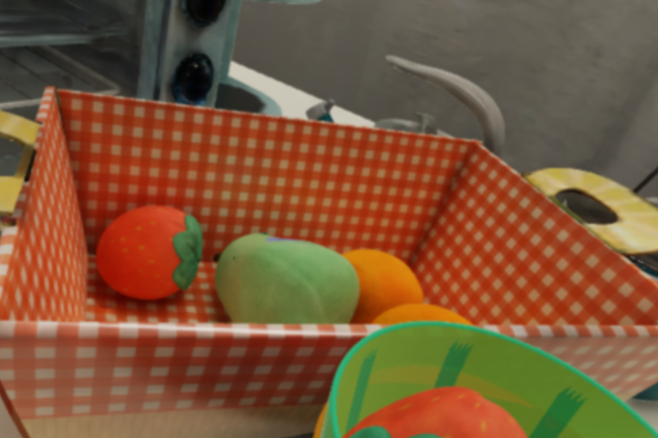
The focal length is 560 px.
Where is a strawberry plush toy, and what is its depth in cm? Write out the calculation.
Pixel: (145, 236)
Edges: (96, 252), (202, 252)
Apparent span = 202 - 96 = 106 px
Physical span ≈ 5.4 cm
Depth = focal length * physical span / apparent span = 560 * 5.4 / 106 = 28.5 cm
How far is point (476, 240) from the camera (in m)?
0.329
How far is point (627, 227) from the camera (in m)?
0.271
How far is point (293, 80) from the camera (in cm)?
119.5
